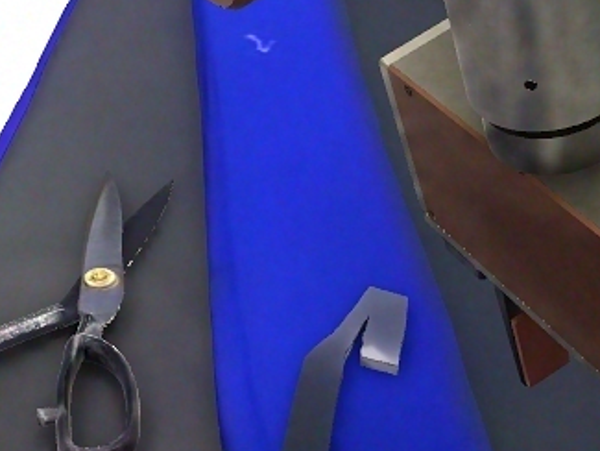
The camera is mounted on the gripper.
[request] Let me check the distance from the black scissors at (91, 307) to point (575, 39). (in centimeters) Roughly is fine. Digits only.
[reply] 36
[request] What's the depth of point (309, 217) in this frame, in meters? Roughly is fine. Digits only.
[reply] 0.75
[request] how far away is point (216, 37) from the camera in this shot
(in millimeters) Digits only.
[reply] 933
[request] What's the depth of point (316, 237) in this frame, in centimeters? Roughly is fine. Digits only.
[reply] 74
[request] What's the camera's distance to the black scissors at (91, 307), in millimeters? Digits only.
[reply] 673
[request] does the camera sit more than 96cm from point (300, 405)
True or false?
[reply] False.
